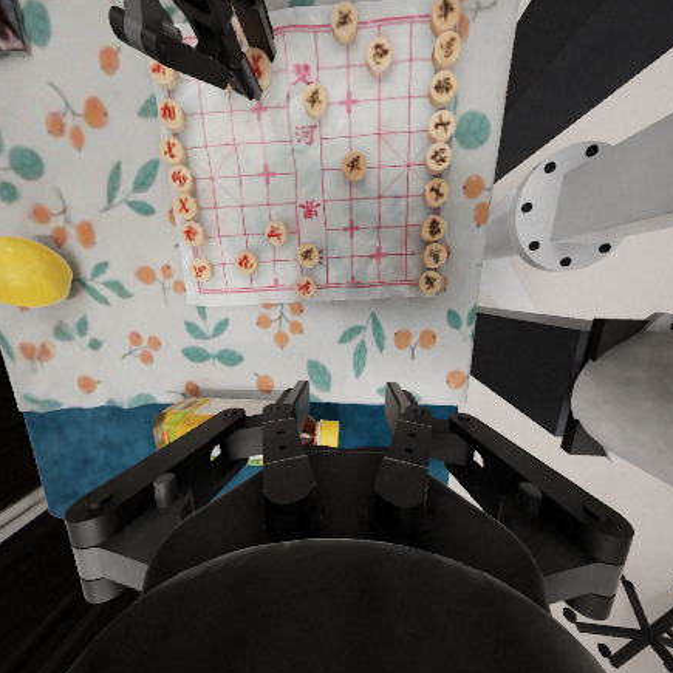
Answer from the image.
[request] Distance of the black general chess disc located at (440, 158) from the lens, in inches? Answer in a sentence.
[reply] The camera sees the black general chess disc located at (440, 158) at a depth of 9.2 inches.
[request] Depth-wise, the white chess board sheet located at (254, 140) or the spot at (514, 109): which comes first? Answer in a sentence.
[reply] Between the spot at (514, 109) and the white chess board sheet located at (254, 140), the nearer to the camera turns out to be the white chess board sheet located at (254, 140).
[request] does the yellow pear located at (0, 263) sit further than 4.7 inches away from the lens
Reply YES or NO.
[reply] YES
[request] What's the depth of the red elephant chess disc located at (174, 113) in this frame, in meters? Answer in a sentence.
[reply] Measured from the camera, the red elephant chess disc located at (174, 113) is 0.250 meters away.
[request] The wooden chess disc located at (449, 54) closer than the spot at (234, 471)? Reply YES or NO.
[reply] NO
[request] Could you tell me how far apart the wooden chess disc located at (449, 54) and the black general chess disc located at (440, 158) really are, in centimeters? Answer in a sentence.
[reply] The Euclidean distance from the wooden chess disc located at (449, 54) to the black general chess disc located at (440, 158) measures 8.2 centimeters.
